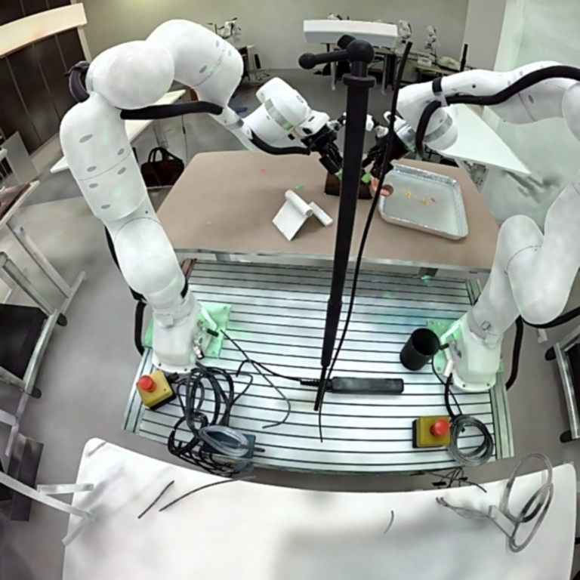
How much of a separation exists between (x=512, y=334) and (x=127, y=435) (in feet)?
7.861

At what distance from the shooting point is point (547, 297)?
1.222 ft

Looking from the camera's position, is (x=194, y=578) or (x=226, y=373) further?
(x=226, y=373)

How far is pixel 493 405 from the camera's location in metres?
0.629

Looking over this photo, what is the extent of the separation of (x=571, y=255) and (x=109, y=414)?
6.449ft

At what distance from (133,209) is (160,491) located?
1.821 ft

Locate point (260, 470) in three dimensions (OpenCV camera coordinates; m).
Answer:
(-0.140, 0.849, 1.195)

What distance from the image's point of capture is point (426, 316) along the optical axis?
0.814m

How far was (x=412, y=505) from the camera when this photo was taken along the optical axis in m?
0.434

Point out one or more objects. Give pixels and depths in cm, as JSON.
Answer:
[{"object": "emergency stop button", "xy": [150, 394], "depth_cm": 63.2}, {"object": "white stand", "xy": [288, 228], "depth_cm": 81.0}, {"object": "black elongated box", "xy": [374, 385], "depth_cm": 65.9}, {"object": "silver metal tray", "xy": [421, 215], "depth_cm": 86.0}]

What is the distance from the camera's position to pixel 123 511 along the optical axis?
1.401ft

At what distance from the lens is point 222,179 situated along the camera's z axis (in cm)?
101.8

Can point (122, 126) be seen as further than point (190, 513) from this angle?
No

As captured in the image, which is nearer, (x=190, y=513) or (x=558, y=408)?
(x=190, y=513)

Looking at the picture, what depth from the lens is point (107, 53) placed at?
26.0cm

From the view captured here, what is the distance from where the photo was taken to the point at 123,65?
24.8cm

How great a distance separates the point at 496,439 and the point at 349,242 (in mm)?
699

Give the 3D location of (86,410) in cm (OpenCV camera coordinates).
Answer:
(-120.2, 71.1, 134.4)
